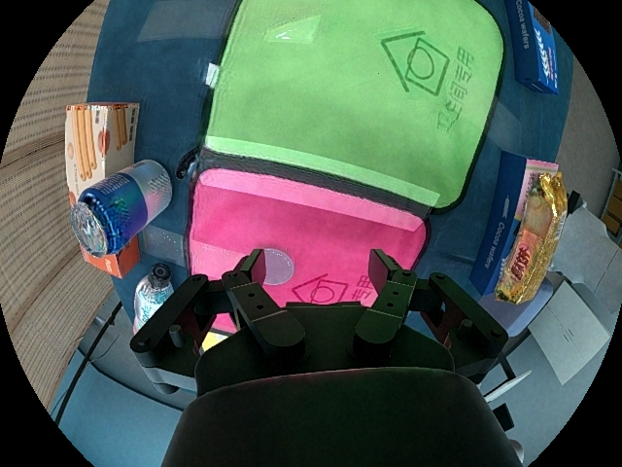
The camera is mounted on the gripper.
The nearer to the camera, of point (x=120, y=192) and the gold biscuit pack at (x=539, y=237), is point (x=120, y=192).
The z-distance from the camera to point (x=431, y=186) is 8.5 in.
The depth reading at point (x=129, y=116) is 6.0 in.
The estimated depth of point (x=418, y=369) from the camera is 1.0 in.
